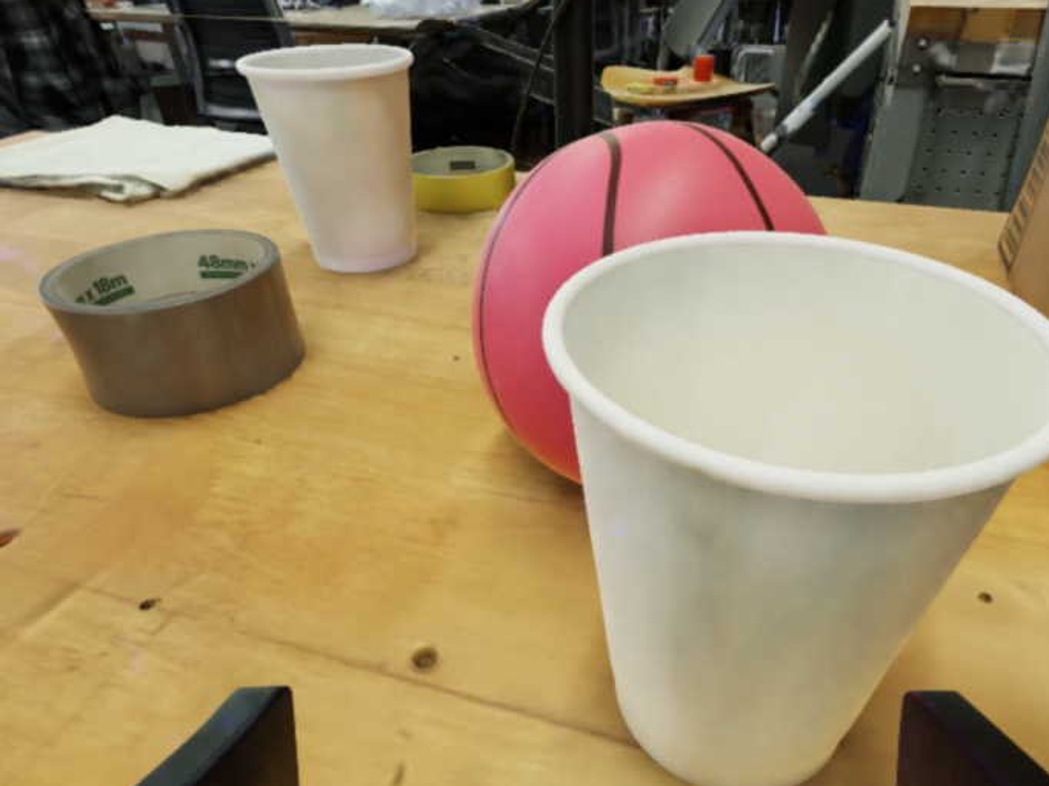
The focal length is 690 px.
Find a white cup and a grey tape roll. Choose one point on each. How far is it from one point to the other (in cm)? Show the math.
White cup: at (877, 419), depth ≈ 16.0 cm
Grey tape roll: at (239, 329), depth ≈ 28.5 cm
Difference across the image ≈ 21.4 cm
Depth difference = 28.5 - 16.0 = 12.5 cm
Distance = sqrt(difference across the image^2 + depth difference^2) = sqrt(21.4^2 + 12.5^2) = 24.8 cm
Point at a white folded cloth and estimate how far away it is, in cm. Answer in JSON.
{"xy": [137, 148], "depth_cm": 56.8}
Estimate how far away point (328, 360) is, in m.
0.33
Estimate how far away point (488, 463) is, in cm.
26.3
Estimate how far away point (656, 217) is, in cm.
17.4
